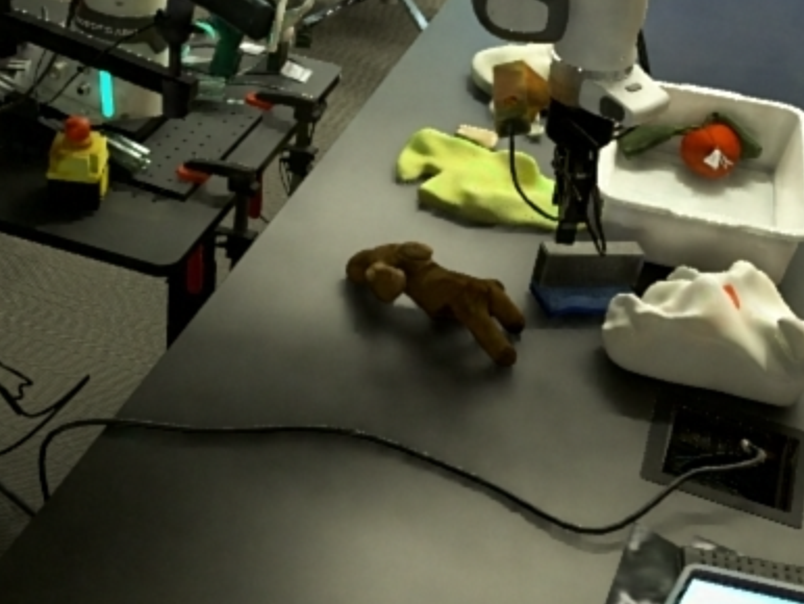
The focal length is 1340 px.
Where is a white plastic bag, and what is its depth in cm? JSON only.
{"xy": [740, 344], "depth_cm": 146.6}
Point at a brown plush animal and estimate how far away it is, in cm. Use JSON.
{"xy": [432, 288], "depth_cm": 155.7}
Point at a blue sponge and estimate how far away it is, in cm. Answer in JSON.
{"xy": [584, 300], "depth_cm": 162.6}
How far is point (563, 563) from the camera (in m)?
1.298
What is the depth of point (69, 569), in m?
1.261
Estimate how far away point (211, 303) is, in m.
1.616
